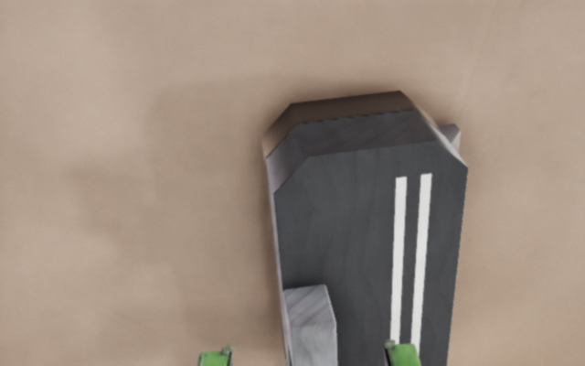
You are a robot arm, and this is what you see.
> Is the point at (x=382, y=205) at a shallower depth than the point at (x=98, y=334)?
yes
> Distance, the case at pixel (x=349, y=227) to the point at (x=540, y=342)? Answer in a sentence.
The distance is about 14.1 centimeters.
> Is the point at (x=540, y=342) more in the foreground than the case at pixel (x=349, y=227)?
no
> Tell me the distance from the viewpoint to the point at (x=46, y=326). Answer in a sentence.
I'd say 22.0 centimeters.
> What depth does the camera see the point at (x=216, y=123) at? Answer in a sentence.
I'd estimate 18.7 centimeters.
